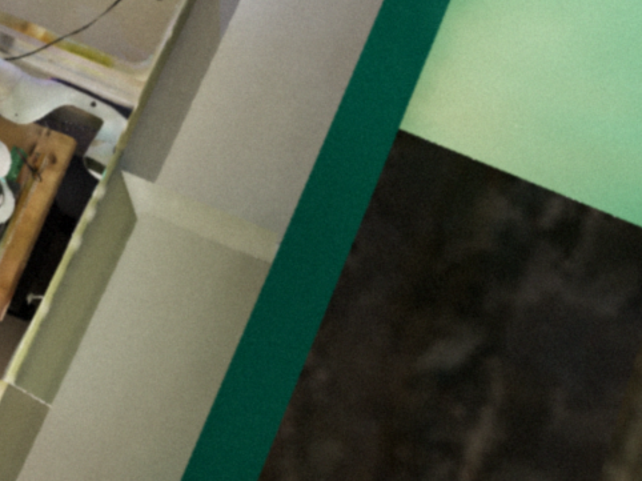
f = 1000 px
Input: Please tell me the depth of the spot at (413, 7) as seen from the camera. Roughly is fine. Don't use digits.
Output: one hundred forty-one centimetres
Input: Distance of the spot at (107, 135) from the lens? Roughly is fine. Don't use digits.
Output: two hundred thirty-six centimetres
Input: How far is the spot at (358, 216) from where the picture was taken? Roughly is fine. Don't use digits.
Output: one hundred thirty-two centimetres
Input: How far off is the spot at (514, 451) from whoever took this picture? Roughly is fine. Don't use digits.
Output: three hundred sixty-nine centimetres
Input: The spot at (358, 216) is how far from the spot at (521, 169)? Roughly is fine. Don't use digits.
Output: two hundred seventy centimetres
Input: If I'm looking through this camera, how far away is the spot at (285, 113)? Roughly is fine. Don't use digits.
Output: one hundred eighty-seven centimetres
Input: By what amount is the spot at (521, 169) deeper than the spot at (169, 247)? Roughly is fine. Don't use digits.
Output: two hundred twelve centimetres
